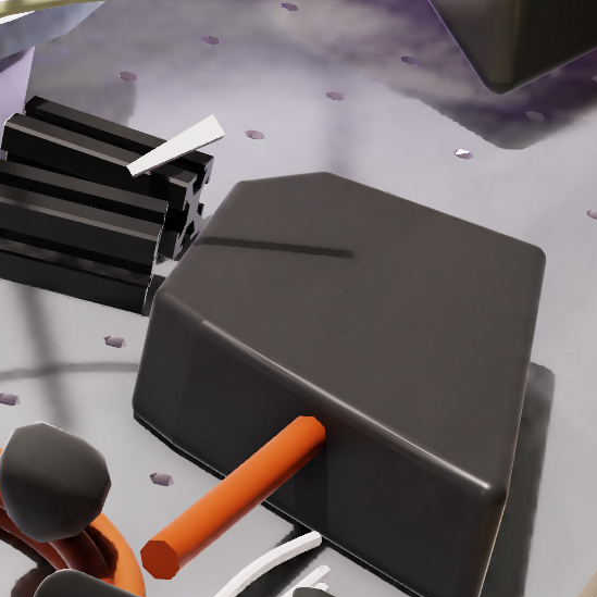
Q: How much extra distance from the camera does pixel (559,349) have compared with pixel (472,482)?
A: 12.7cm
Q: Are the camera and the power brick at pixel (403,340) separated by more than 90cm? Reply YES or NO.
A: NO
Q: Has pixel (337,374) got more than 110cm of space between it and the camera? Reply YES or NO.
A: NO
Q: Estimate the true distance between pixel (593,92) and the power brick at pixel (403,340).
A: 24.1cm
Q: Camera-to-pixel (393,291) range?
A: 71.4cm
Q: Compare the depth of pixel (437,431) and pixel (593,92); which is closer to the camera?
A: pixel (437,431)
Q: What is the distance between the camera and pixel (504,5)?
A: 85.4cm
